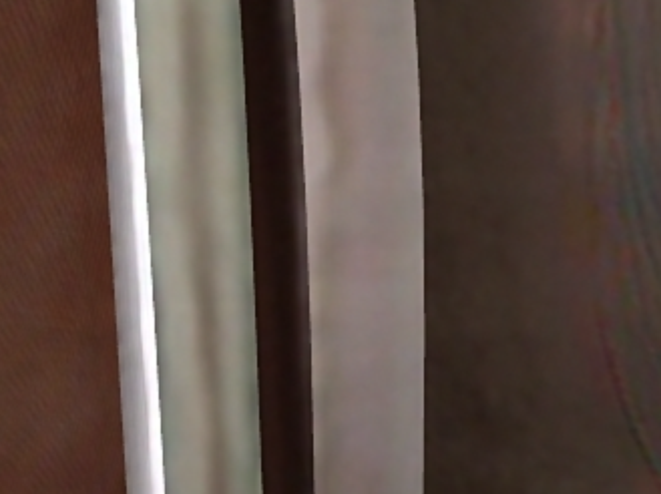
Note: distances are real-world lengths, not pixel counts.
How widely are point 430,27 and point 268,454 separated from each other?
0.497 feet

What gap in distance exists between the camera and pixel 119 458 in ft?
1.259

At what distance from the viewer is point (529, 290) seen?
292 mm

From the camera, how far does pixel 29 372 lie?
0.327 m

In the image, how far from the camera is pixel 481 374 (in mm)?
314

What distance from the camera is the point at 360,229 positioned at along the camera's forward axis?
0.107 meters

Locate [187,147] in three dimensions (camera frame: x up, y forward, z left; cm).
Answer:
(0.8, 10.2, 1.1)

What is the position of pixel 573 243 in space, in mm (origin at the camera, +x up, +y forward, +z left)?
(1, 279, -53)

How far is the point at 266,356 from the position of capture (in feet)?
0.444

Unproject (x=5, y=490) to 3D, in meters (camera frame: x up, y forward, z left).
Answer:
(-0.064, 0.337, 0.086)

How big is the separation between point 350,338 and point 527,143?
6.73 inches

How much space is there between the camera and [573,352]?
29.4 centimetres

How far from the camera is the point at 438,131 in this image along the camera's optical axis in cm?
28.4

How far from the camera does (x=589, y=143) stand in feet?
0.867
